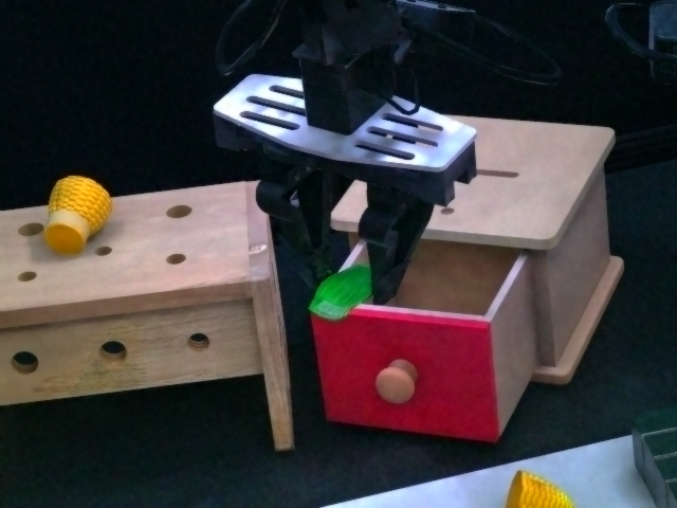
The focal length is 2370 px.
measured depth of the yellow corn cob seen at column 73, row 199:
1.5 meters.
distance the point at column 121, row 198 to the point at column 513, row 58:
0.3 meters.
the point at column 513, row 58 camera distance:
1.7 meters.
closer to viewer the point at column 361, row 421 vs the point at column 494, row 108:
The point at column 361, row 421.
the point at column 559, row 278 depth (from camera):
1.5 meters.
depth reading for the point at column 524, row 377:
1.5 meters.
